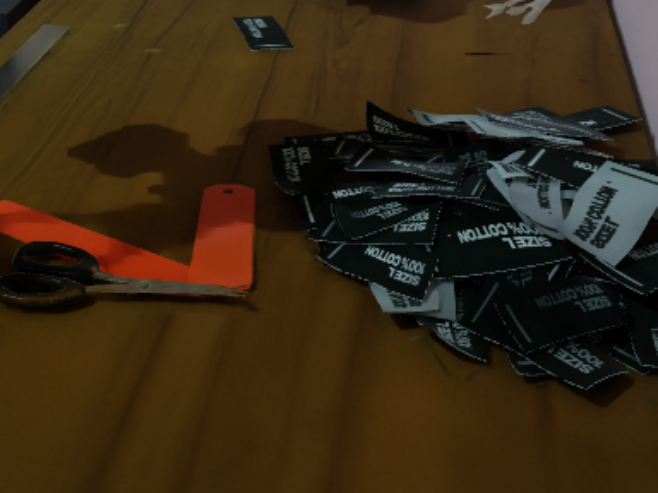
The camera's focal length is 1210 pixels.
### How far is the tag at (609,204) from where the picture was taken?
30.9 inches.

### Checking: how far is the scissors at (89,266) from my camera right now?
29.6 inches.

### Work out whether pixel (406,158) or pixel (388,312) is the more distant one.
Pixel (406,158).

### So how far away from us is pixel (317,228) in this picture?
31.8 inches.

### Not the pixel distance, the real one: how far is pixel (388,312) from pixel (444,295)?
1.9 inches.

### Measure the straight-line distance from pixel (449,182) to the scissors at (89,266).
9.8 inches.

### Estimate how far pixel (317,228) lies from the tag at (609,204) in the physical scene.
7.4 inches.

